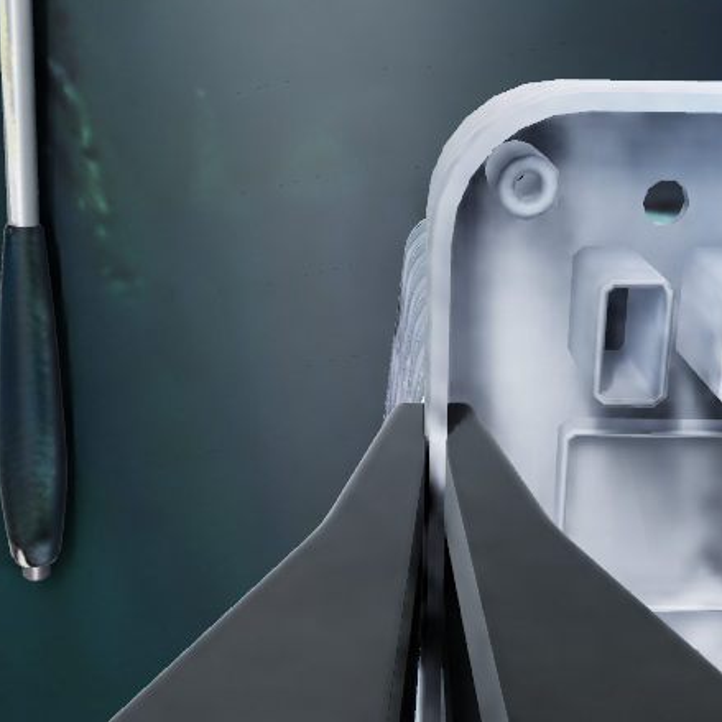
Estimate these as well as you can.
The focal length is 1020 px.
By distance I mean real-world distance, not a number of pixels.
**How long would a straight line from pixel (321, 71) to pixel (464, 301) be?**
24.6 cm

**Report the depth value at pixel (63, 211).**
37.0 cm

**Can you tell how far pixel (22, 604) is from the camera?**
41.8 cm

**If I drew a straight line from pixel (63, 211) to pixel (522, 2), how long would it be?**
17.4 cm

